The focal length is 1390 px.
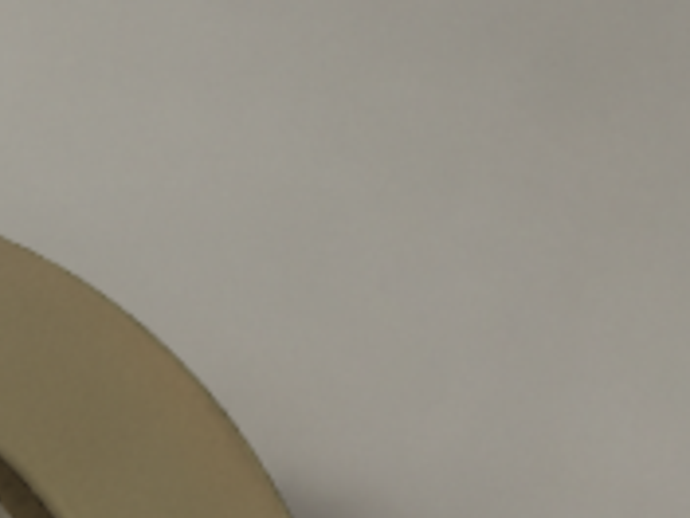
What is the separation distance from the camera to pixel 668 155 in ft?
0.663

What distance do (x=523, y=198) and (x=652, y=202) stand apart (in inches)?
0.72

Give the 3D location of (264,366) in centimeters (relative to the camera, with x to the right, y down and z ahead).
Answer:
(-1.1, 1.5, 18.9)

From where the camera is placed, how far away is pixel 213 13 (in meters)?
0.205

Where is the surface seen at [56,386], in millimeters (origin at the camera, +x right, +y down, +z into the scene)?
(-25, 11, 121)

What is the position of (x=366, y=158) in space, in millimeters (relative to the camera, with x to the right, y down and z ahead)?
(3, -14, 199)

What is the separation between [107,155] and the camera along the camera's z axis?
19.7 centimetres

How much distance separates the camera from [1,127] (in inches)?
7.77

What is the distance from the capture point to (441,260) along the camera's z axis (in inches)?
7.69

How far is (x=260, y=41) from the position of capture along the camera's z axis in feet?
0.669

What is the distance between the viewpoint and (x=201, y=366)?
18.8cm

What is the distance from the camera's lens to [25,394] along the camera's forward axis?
120 mm

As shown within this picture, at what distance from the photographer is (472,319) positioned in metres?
0.193
